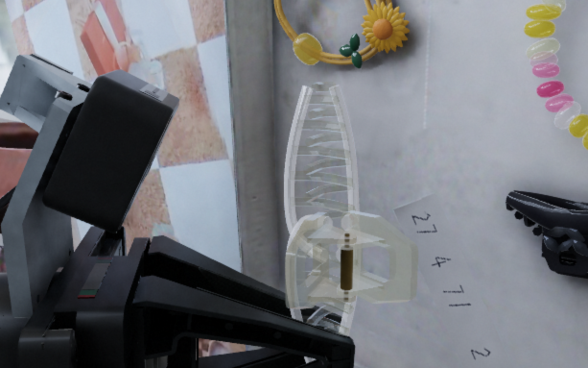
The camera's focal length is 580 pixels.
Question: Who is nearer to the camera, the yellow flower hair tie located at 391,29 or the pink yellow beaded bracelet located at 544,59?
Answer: the pink yellow beaded bracelet

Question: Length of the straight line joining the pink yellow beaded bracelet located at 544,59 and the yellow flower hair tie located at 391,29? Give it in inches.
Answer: 2.3 in

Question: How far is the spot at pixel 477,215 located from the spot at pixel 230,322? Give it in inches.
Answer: 4.2 in

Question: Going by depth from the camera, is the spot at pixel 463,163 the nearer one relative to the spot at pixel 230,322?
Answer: no

